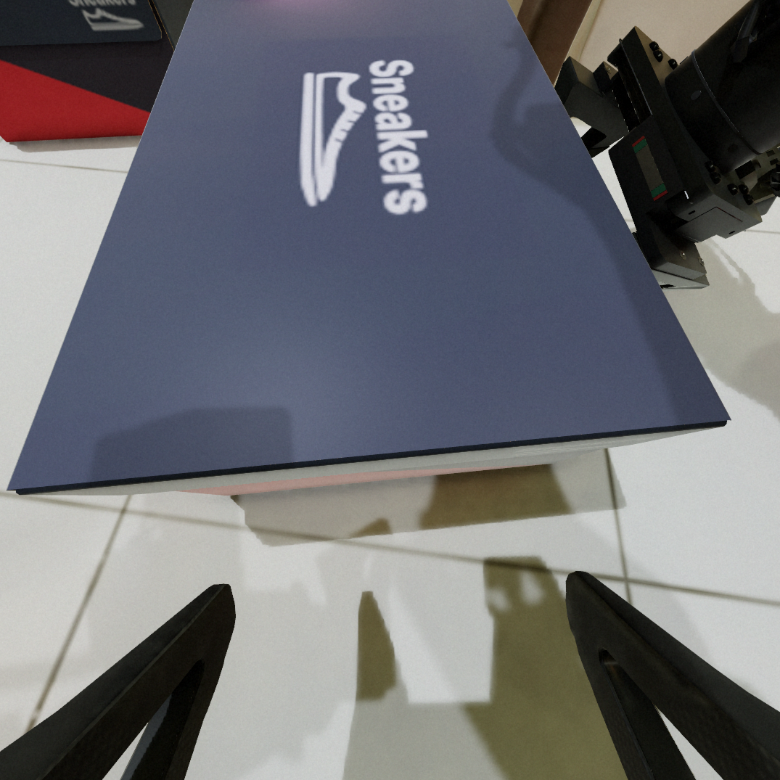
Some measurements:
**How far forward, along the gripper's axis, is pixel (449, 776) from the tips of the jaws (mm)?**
20

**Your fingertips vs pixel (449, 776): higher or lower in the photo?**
higher

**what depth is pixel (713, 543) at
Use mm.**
181

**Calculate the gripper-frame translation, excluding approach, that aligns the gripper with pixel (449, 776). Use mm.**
right: 25, down: 141

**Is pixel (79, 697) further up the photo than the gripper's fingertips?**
no

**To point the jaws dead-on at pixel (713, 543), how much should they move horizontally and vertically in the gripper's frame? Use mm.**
right: 193, down: 68

